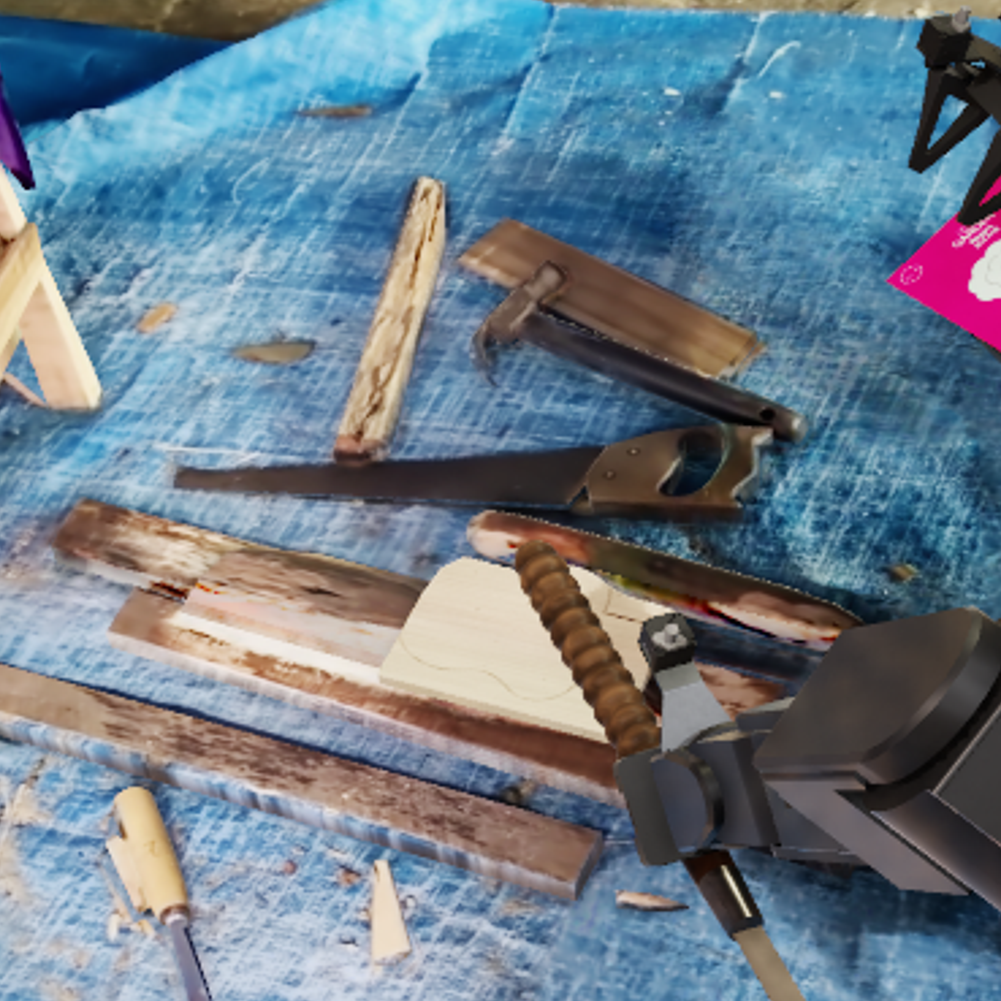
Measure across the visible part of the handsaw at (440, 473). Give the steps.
True size ≈ 48.6 cm
Edge pixels: (177, 473), (758, 473)
Size in pixels = 758 - 177 = 581 px
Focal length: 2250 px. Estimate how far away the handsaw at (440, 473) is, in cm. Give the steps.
Distance = focal length × true size / size in pixels = 2250 × 48.6 / 581 = 188.2 cm
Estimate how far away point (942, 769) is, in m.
0.877
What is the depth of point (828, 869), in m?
1.519
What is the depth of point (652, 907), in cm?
152.8
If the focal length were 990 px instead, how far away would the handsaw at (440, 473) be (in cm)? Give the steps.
Distance = focal length × true size / size in pixels = 990 × 48.6 / 581 = 82.8 cm
